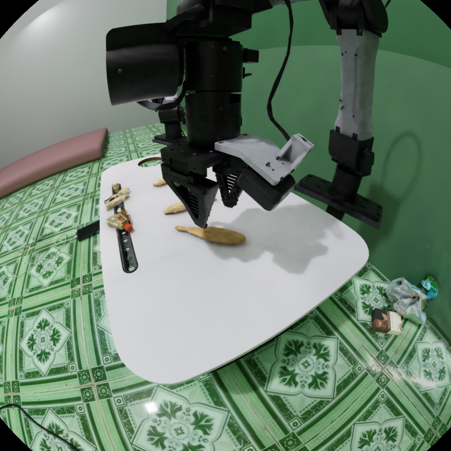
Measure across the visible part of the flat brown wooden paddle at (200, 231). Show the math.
Physical size: about 10.9 cm
Edge pixels: (175, 227), (245, 239)
Size in the image = sqrt((245 - 175)^2 + (239 - 227)^2) = 71 px
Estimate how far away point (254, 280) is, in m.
0.242
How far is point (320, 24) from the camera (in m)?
0.392
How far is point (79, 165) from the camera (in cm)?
125.3
